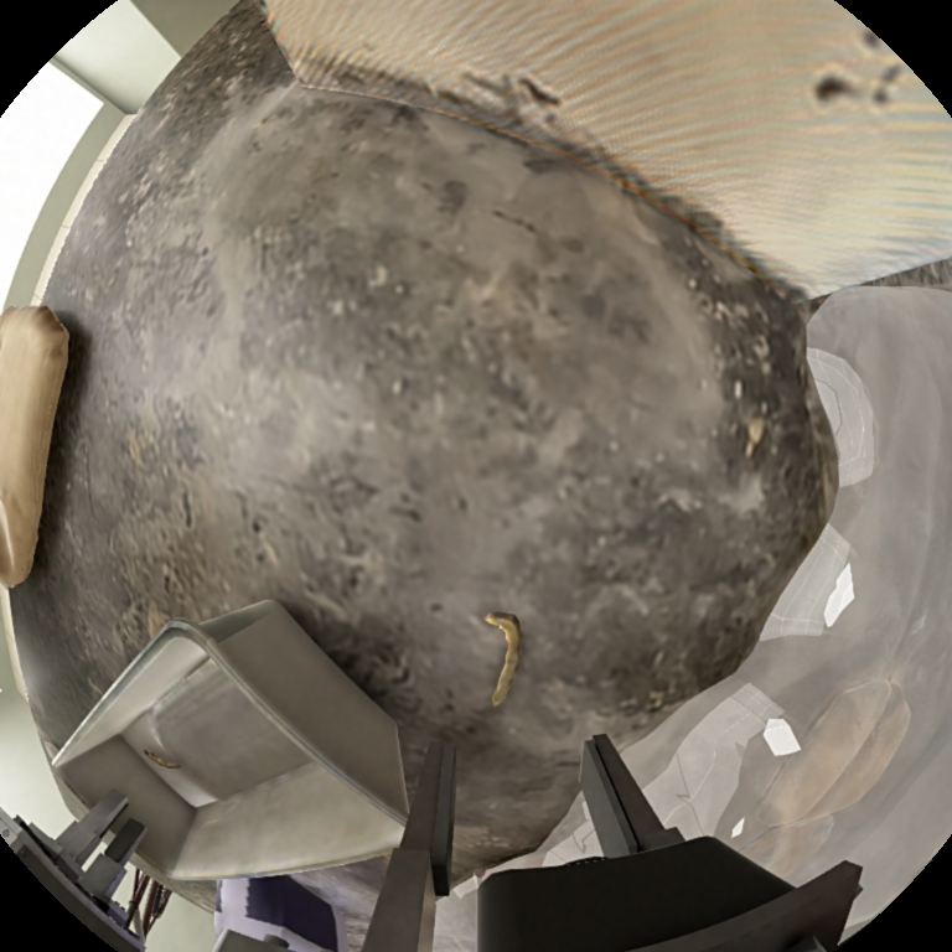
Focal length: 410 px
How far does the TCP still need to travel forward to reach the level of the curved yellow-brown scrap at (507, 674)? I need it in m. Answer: Approx. 0.089 m.
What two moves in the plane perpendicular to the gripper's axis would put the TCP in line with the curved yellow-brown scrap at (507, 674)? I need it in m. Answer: Right by 0.003 m; down by 0.018 m.
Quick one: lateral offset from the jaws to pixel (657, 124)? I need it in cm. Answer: Right by 5.8 cm.
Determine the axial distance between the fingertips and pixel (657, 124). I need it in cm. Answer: Approx. 1.4 cm.
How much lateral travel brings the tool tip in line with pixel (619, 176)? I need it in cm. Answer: Right by 5.6 cm.
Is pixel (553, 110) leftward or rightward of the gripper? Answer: Right.
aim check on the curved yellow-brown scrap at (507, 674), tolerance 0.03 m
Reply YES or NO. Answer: YES.
